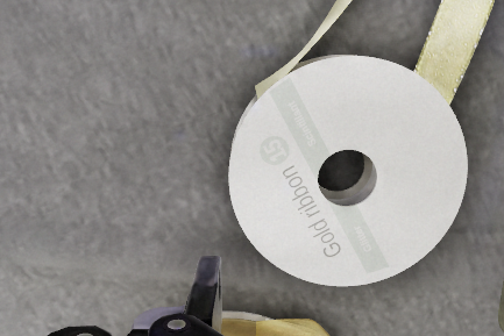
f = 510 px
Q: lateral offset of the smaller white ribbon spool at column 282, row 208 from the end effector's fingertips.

1.0 in to the left

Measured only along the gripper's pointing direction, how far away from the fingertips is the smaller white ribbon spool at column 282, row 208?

approximately 0.6 in

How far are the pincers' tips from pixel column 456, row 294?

approximately 2.7 in

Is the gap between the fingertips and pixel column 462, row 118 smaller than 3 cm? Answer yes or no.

no

